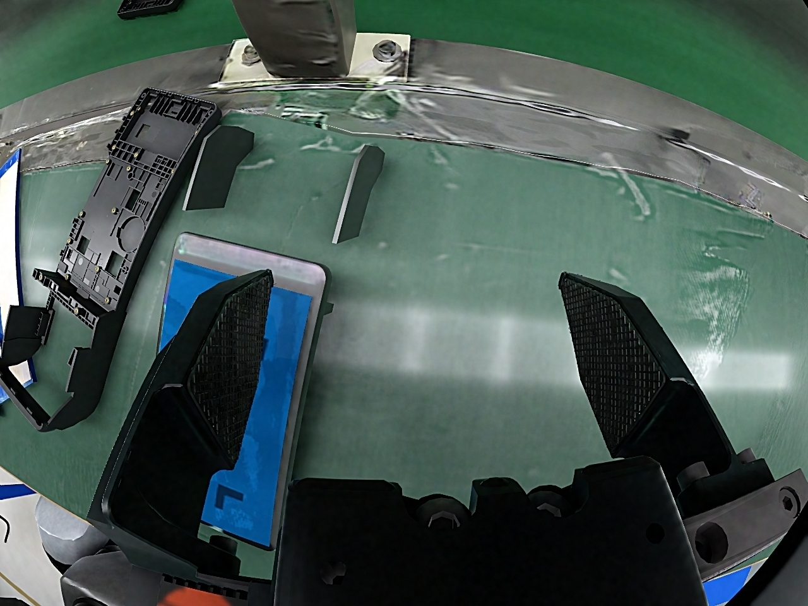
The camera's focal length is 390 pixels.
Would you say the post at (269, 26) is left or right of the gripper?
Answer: Pretty sure it's left.
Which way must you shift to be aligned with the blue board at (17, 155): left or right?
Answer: Left for the blue board at (17, 155).
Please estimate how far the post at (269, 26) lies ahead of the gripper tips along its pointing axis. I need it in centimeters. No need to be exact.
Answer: About 11 cm.
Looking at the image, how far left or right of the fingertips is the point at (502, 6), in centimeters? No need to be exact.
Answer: Roughly 7 cm to the right.
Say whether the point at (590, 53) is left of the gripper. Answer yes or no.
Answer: No.
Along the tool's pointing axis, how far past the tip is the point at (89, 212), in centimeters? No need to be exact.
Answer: 10 cm.
